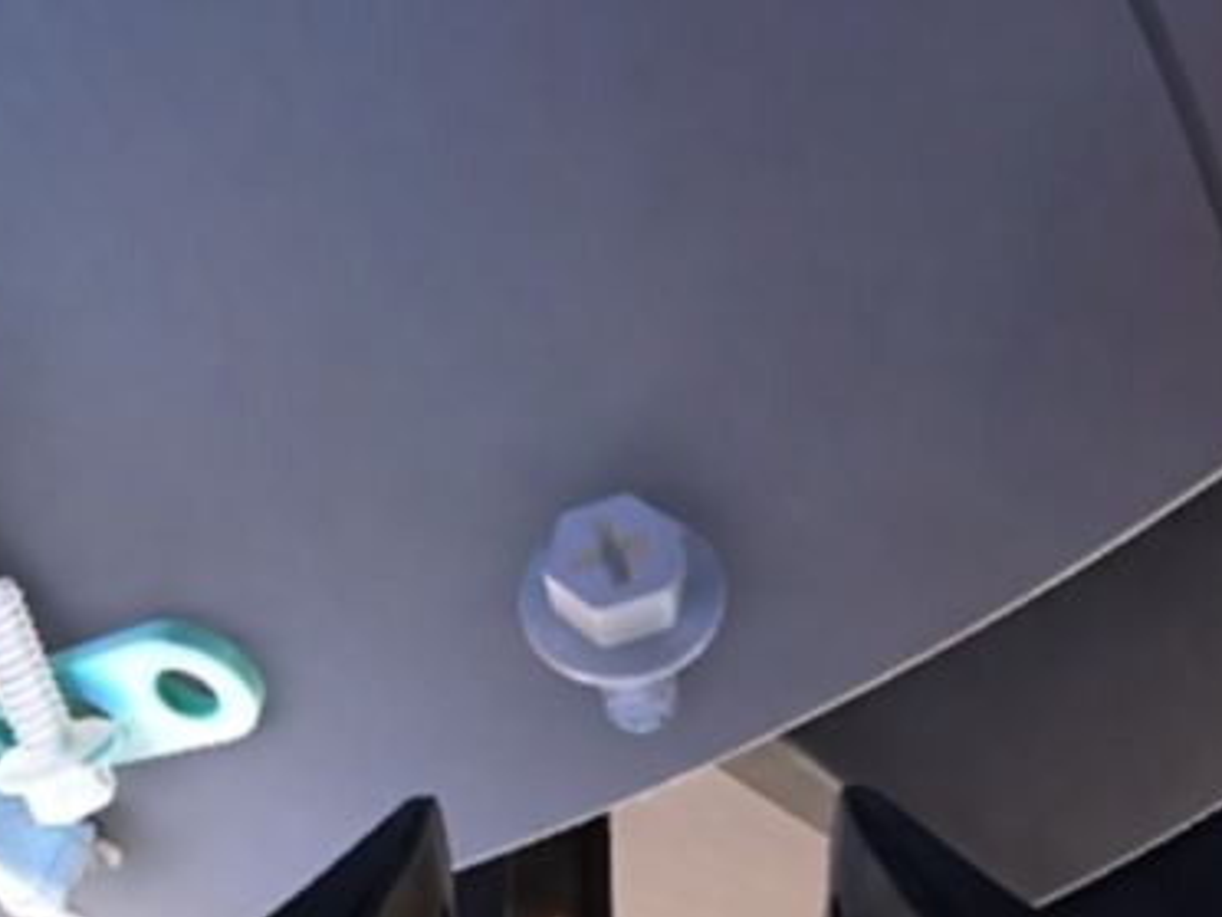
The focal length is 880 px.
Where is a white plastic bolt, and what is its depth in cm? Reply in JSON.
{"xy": [70, 754], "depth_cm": 15.4}
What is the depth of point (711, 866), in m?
1.470
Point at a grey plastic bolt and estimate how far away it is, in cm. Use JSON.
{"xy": [592, 616], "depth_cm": 12.6}
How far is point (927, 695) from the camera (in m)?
0.396
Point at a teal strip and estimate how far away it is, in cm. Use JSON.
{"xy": [202, 652], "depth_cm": 16.0}
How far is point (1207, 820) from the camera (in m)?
0.514
